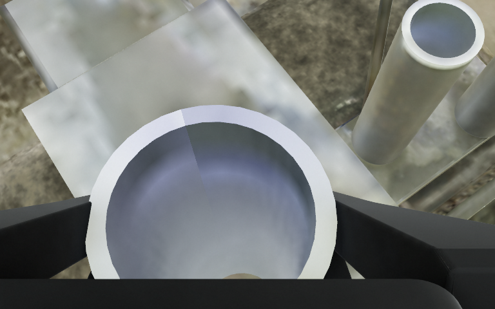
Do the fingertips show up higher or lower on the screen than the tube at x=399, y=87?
lower

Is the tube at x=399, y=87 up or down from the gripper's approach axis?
down

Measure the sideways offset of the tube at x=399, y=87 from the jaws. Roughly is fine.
10 cm to the right

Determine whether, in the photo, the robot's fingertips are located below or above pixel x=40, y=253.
above

